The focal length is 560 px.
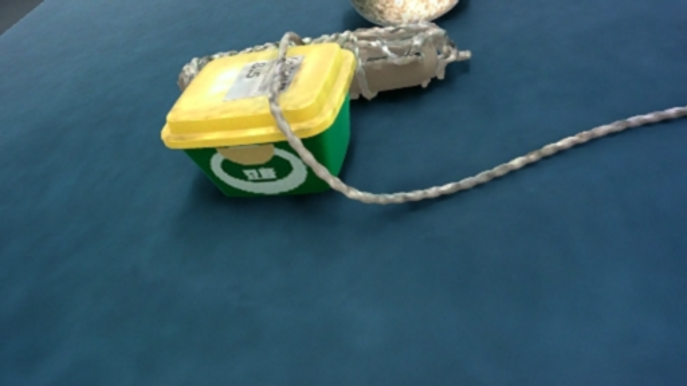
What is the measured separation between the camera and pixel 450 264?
0.224m

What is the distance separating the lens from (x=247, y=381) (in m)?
0.207

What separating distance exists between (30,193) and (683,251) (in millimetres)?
359

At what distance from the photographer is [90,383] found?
22.5 centimetres

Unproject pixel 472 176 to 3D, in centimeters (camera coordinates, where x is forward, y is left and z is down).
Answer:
(26.1, -6.1, -0.8)

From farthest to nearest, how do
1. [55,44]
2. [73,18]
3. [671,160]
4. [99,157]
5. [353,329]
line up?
[73,18] → [55,44] → [99,157] → [671,160] → [353,329]

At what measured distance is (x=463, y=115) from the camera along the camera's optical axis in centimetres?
30.0

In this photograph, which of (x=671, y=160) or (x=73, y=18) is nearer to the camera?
(x=671, y=160)

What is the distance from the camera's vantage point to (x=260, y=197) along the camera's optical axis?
0.290 meters

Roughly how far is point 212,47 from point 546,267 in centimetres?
34.9

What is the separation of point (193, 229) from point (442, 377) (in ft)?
0.499

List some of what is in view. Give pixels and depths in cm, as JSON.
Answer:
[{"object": "beige cord", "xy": [522, 160], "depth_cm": 25.4}]

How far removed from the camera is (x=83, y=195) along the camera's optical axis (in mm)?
337

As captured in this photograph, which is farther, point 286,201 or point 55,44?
point 55,44

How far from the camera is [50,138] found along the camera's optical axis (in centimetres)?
41.0

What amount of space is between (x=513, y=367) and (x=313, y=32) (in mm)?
321

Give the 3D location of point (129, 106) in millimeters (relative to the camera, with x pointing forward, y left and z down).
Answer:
(418, 161, -65)

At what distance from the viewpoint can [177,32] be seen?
0.514 meters
